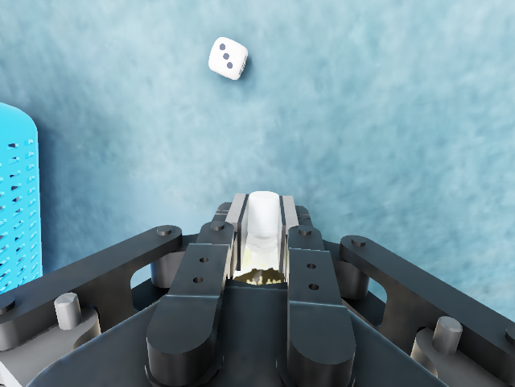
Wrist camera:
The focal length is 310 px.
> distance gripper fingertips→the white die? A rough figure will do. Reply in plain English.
The gap from the gripper tips to the white die is around 9cm.
